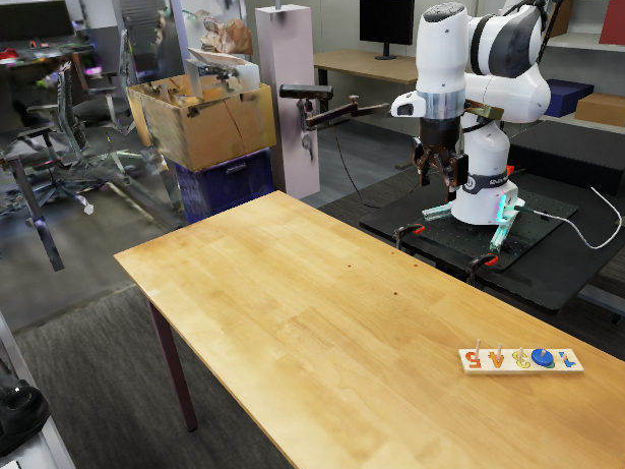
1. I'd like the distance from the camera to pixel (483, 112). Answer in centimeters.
The depth at pixel (483, 112) is 82.2cm.
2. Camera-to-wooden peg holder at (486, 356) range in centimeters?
Along the camera's viewing axis, the wooden peg holder at (486, 356) is 87.2cm out.
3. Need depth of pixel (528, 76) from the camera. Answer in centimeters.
The distance from the camera to pixel (528, 76) comes out to 102.4cm.
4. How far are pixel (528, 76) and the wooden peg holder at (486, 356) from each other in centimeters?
Pixel (528, 76) and the wooden peg holder at (486, 356) sit about 63.8cm from each other.
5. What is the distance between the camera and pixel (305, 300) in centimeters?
Pixel (305, 300) appears at a camera distance of 106.5cm.
